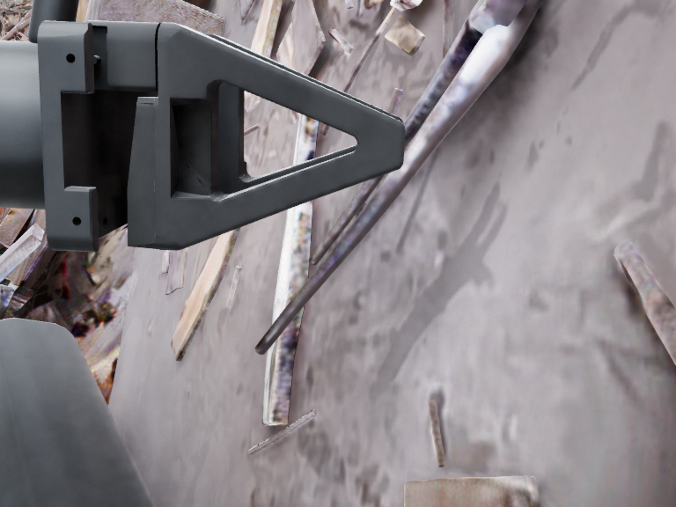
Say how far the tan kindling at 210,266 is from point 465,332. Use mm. Just about 245 millimetres.
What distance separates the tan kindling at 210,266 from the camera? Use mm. Somewhere near 478 millimetres.
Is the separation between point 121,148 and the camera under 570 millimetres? yes
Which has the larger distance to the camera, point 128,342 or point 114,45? My answer is point 128,342.
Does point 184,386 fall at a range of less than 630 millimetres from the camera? yes
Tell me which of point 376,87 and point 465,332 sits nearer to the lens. Going with point 465,332.
